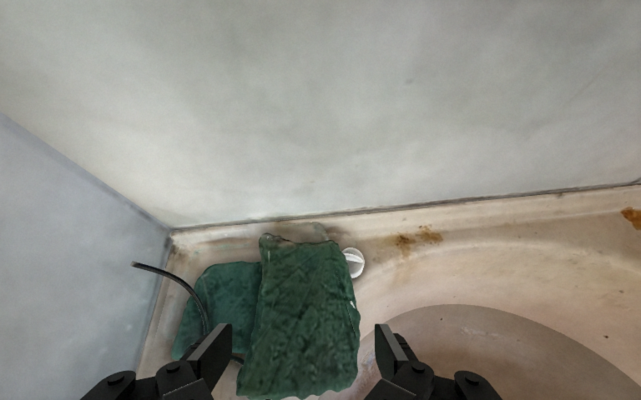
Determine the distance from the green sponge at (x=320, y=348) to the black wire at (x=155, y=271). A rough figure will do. 12 cm
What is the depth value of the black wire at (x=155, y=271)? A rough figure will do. 16 cm
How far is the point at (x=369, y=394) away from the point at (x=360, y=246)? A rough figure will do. 16 cm
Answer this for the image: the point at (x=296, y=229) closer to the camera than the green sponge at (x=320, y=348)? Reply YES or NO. NO
